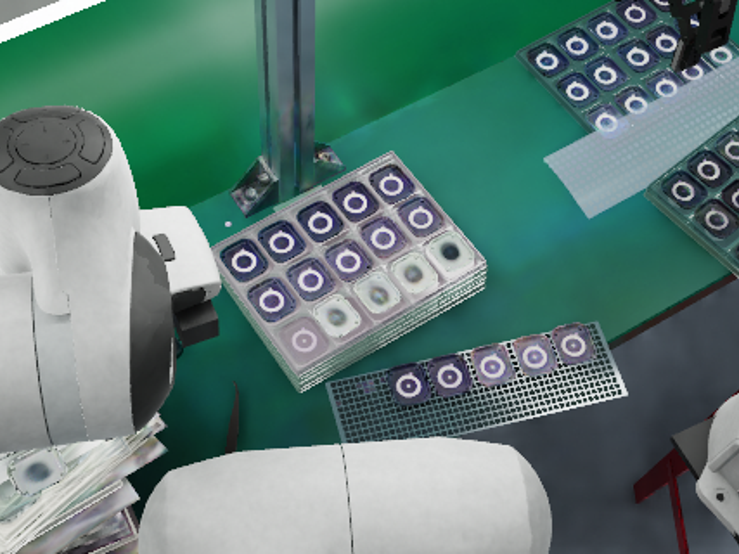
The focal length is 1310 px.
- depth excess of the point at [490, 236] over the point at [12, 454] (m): 0.33
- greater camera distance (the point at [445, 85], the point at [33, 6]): point at [445, 85]
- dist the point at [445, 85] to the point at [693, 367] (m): 0.86
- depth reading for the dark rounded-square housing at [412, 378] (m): 1.25
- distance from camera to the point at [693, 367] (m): 2.10
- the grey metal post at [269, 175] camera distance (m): 1.33
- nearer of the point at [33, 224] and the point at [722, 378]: point at [33, 224]
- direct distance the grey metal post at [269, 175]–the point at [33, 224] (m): 0.66
